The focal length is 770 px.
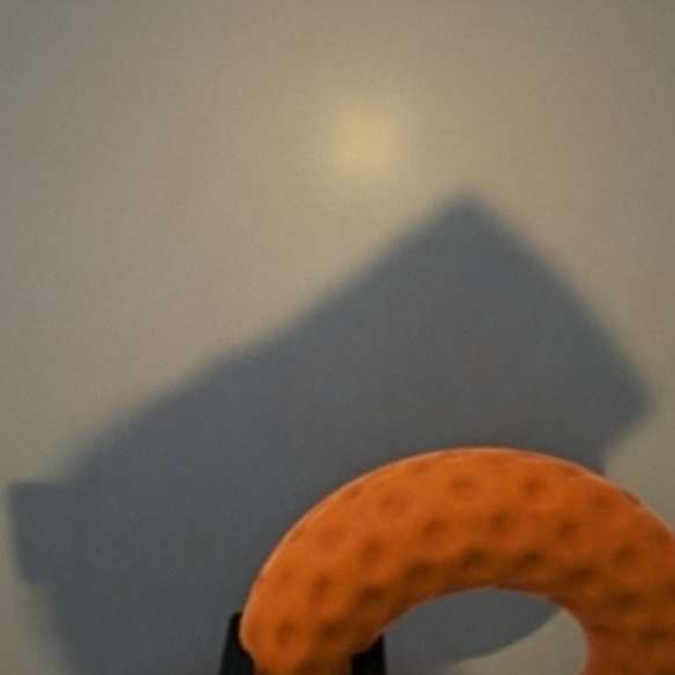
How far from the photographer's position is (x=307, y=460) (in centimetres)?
19.8

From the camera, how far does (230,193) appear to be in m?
0.178

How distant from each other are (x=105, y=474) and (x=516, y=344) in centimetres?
10.9

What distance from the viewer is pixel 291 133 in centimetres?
17.5

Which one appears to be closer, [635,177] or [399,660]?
[635,177]

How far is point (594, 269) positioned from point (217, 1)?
0.345ft

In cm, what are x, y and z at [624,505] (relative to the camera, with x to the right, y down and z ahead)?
(4.8, 2.8, 12.9)

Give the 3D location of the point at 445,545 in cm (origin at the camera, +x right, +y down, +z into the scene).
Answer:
(1.7, 3.3, 12.3)

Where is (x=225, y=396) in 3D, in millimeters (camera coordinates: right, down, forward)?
(-28, 15, 193)

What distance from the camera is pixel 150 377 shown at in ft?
0.627

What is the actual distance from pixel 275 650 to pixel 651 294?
0.119 metres

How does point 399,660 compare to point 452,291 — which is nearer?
point 452,291

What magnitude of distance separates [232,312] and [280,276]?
15 millimetres

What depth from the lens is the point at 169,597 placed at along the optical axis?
209 millimetres

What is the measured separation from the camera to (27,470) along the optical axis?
198 mm

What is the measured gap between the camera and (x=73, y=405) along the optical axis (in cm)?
19.3

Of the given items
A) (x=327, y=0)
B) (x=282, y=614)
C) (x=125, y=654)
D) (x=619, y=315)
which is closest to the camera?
(x=282, y=614)

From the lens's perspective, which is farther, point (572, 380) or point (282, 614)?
point (572, 380)

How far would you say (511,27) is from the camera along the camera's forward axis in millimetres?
168

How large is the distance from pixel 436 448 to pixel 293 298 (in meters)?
0.053

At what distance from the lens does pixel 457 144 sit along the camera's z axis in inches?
6.90

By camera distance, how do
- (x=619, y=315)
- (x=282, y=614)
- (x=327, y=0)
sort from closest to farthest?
(x=282, y=614), (x=327, y=0), (x=619, y=315)

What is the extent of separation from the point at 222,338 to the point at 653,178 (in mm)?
108
